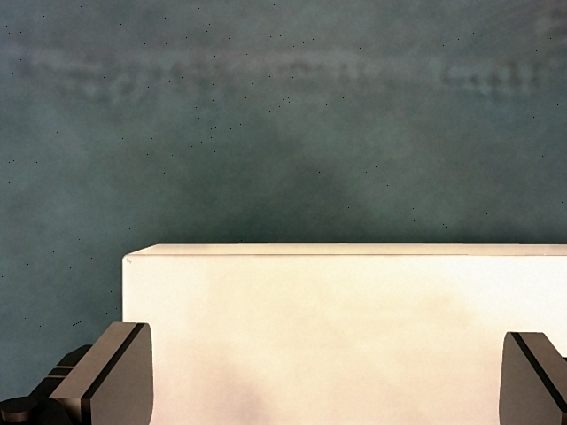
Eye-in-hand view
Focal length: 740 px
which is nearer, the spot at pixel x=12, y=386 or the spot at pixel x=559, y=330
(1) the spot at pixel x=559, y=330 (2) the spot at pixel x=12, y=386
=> (1) the spot at pixel x=559, y=330
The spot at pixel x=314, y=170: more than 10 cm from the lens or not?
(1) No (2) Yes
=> (2) Yes
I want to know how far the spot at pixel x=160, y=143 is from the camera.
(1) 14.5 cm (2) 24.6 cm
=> (2) 24.6 cm
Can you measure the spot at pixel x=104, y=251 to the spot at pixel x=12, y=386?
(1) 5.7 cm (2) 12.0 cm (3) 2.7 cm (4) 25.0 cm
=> (1) 5.7 cm
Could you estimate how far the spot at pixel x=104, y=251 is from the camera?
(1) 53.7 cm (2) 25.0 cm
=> (2) 25.0 cm
